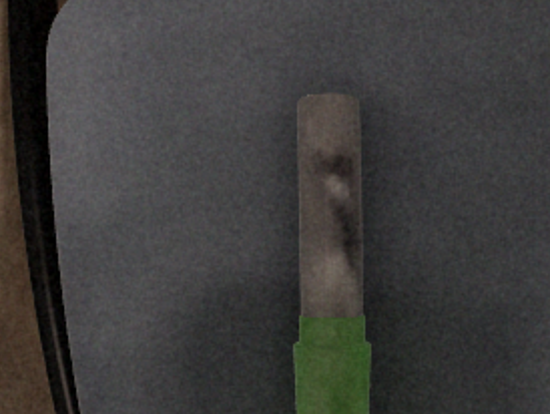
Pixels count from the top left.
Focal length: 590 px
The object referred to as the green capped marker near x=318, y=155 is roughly 0.058 metres long.
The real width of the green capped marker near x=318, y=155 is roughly 0.016 metres.
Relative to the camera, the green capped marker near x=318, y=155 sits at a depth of 0.146 metres.
